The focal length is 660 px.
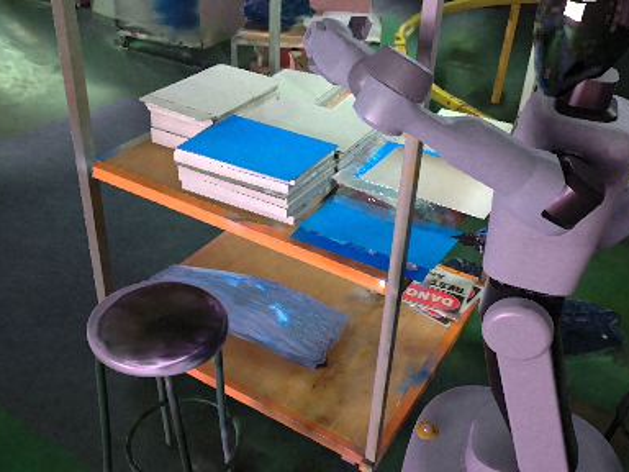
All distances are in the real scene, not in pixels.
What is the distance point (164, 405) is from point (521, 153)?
4.214 feet

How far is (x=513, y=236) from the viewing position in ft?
4.315

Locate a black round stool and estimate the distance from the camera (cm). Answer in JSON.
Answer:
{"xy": [177, 322], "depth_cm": 153.5}

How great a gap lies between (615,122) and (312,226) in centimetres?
72.8

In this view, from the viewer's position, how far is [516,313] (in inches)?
53.41

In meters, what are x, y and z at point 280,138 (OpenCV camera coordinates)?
(-0.093, -0.269, 1.836)

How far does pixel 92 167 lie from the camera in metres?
1.927

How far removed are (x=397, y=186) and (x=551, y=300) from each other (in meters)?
0.551

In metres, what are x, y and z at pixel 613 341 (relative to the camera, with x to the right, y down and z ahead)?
(1.116, 0.395, 2.509)

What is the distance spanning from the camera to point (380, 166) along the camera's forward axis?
1.880 meters

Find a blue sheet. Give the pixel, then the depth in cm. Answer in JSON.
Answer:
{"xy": [352, 226], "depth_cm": 166.8}

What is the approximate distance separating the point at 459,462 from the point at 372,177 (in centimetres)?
78.0

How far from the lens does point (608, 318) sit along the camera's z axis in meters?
2.614

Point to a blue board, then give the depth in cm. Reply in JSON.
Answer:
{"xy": [284, 163], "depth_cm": 171.3}

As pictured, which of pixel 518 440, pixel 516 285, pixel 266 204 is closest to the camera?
pixel 516 285

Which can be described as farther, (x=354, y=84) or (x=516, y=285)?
(x=516, y=285)

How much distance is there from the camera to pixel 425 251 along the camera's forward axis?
159.0 cm

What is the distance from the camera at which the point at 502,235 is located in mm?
1329

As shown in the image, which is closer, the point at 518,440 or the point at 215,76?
the point at 518,440

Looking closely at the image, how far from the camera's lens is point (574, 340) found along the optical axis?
2.482m
